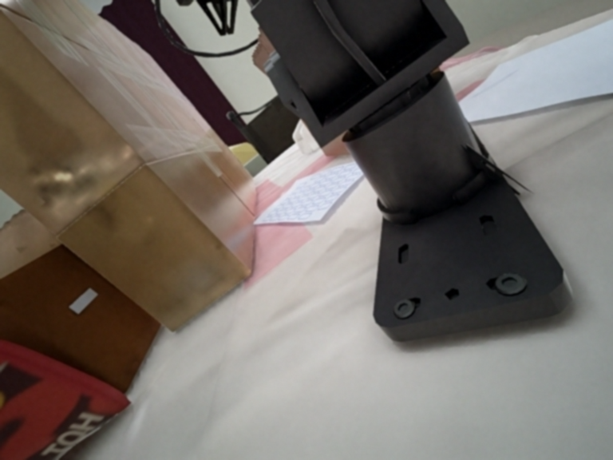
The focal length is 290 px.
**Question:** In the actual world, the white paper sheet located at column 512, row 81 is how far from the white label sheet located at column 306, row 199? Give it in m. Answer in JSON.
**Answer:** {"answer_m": 0.240}

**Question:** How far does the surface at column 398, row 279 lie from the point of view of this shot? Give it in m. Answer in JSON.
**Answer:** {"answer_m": 0.137}

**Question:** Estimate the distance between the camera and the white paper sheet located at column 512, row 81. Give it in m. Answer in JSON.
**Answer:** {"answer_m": 0.258}

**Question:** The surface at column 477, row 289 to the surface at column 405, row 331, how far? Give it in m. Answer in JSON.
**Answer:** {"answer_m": 0.032}

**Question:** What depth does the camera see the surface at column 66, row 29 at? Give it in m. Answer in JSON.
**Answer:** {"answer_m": 0.306}

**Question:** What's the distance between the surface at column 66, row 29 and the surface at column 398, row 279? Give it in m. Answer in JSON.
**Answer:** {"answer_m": 0.419}

